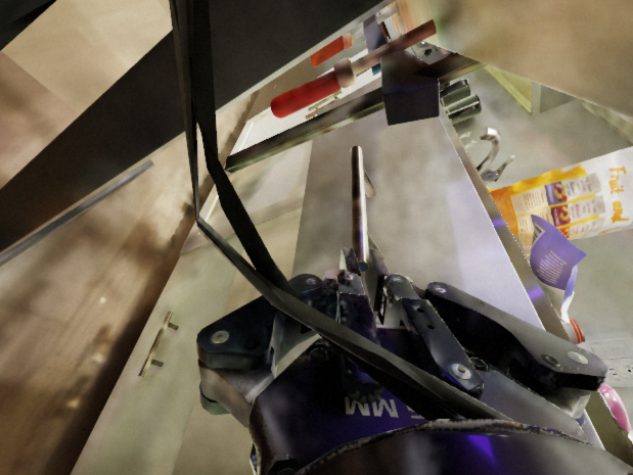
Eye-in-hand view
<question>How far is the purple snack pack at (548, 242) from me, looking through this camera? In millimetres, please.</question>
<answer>approx. 274 mm</answer>
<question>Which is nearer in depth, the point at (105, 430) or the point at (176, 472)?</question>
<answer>the point at (176, 472)</answer>
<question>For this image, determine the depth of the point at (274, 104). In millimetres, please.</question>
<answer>approx. 249 mm</answer>
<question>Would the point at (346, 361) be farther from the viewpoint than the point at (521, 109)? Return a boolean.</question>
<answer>false</answer>
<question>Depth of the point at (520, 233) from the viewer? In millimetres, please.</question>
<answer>approx. 503 mm</answer>
